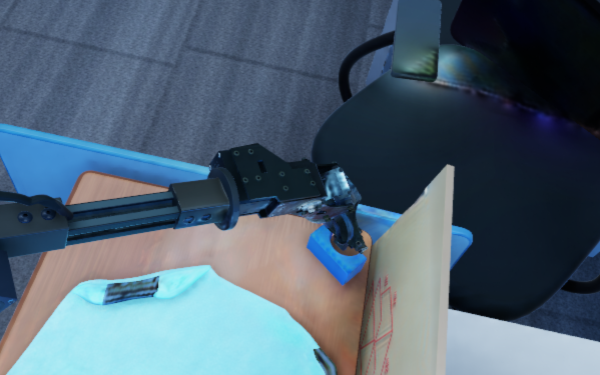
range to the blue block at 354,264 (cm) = 64
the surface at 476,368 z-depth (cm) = 75
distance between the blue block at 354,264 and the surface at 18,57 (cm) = 137
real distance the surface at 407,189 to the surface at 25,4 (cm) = 131
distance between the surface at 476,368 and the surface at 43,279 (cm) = 50
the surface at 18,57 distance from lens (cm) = 166
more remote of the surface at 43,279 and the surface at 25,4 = surface at 25,4
